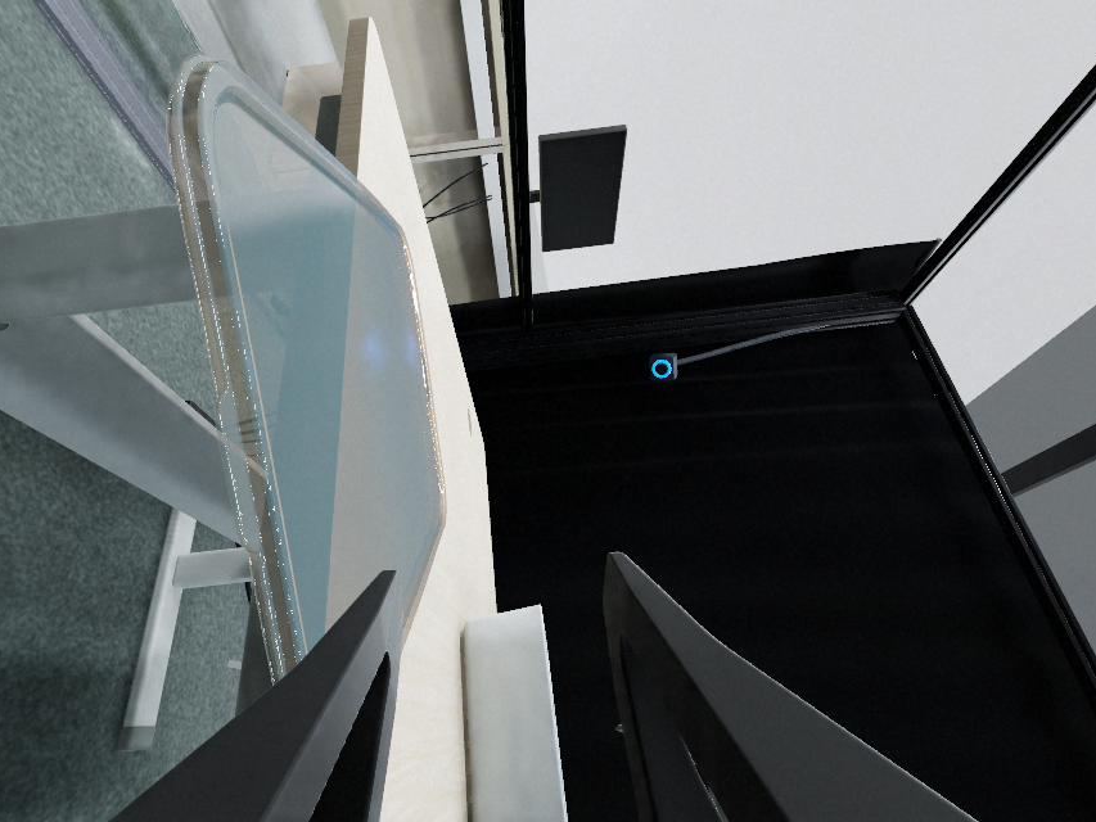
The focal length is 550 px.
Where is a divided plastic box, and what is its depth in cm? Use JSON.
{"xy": [504, 654], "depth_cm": 49.8}
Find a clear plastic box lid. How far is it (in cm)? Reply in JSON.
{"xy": [319, 495], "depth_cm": 19.6}
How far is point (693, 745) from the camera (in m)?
0.066
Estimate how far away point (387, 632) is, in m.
0.096
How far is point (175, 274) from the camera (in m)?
0.348
